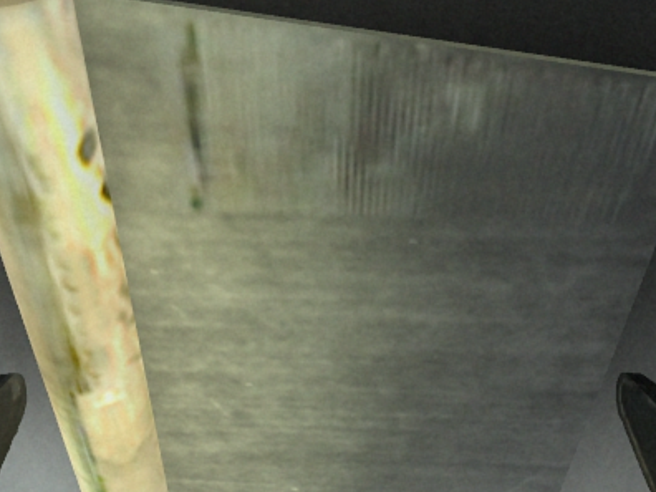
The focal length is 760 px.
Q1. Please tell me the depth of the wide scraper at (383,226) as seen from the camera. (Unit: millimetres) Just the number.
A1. 104

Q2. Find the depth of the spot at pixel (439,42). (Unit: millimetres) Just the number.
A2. 86

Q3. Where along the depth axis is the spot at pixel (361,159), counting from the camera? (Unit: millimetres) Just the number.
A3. 97

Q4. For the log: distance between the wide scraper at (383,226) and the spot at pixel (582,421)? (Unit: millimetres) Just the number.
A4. 57

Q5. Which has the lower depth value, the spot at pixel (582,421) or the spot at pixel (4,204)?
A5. spot at pixel (4,204)

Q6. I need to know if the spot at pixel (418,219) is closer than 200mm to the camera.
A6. Yes.

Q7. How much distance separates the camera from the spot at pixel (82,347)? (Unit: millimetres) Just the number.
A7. 113

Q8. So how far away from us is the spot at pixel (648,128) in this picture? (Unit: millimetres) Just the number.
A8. 92

